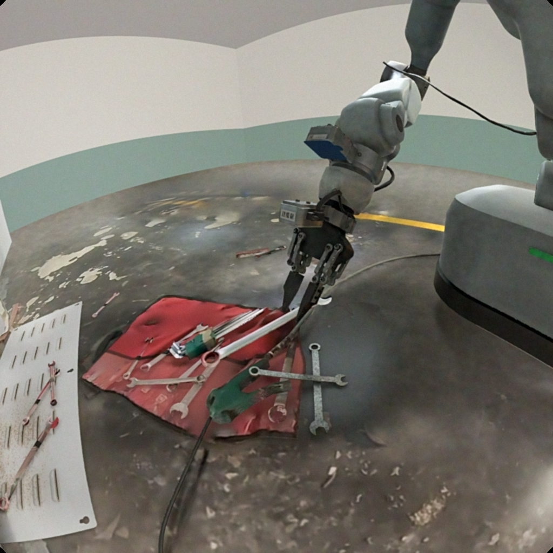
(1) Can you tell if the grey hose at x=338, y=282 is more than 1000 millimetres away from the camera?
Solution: No.
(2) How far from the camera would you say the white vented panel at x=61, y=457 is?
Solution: 242 millimetres.
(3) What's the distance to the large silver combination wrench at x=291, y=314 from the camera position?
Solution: 380 millimetres.
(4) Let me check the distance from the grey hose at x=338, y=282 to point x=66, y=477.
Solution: 676 millimetres.
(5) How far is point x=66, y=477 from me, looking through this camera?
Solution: 216 millimetres.
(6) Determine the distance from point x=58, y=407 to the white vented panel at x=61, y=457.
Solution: 116 millimetres.
